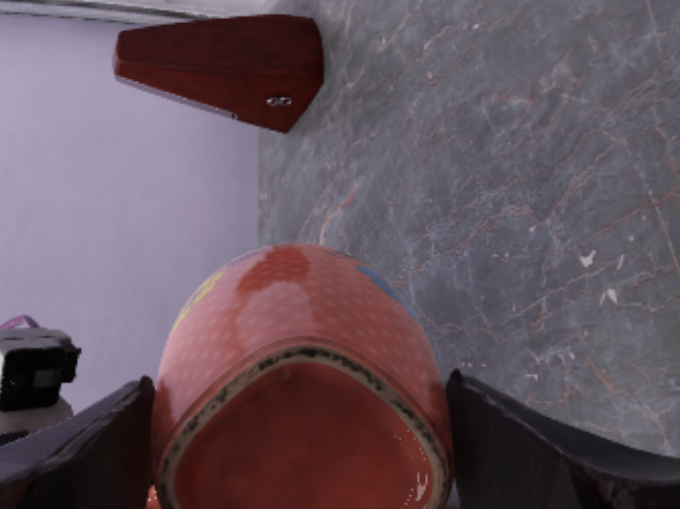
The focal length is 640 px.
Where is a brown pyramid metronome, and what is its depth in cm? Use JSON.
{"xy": [261, 84], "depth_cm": 61.0}
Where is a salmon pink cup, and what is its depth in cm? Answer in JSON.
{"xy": [308, 479], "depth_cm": 11.4}
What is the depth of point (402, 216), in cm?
47.9
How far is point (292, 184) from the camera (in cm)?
68.1
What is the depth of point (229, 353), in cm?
11.9
